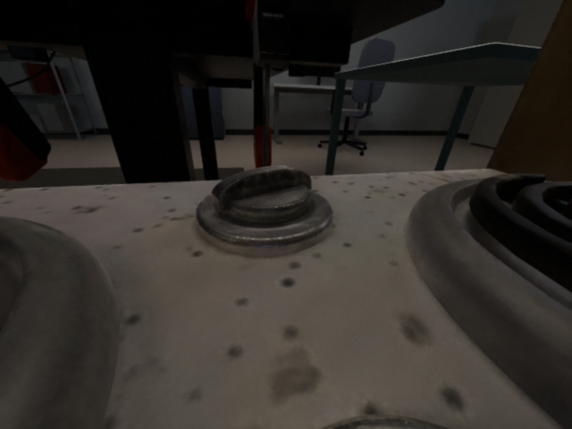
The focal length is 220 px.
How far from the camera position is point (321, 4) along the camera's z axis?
223 millimetres

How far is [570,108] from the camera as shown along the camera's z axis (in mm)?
128

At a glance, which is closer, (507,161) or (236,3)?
(507,161)

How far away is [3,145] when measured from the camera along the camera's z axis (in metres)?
0.220

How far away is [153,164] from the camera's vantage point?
280 millimetres

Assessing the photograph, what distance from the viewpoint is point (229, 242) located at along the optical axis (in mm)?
68

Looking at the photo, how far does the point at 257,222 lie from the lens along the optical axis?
7.4 centimetres

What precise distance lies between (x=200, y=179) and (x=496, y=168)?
1.805m

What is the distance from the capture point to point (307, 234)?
7.1 cm

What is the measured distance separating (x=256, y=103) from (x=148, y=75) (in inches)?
4.61

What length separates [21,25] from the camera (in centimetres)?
21.3

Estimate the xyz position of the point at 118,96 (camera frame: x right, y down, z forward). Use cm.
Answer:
(-18.1, -12.7, 24.2)

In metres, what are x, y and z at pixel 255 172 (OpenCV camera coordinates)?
(-0.011, -0.015, 0.079)

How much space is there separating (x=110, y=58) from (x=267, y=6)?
0.592ft

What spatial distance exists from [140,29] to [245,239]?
0.917ft

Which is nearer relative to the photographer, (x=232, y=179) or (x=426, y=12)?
(x=232, y=179)
